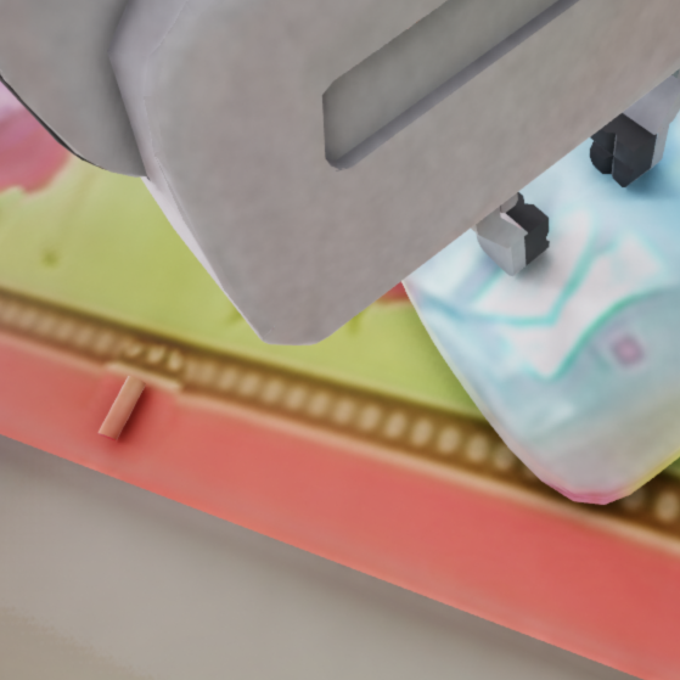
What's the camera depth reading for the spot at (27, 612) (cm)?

23.0 centimeters

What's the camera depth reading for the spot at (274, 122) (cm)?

10.1 centimeters

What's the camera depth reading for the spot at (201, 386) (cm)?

25.2 centimeters

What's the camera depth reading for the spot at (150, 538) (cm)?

22.9 centimeters

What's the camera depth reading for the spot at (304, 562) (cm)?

20.7 centimeters

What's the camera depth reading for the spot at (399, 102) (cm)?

11.4 centimeters

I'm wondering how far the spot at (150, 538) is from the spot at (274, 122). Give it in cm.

17.3 centimeters

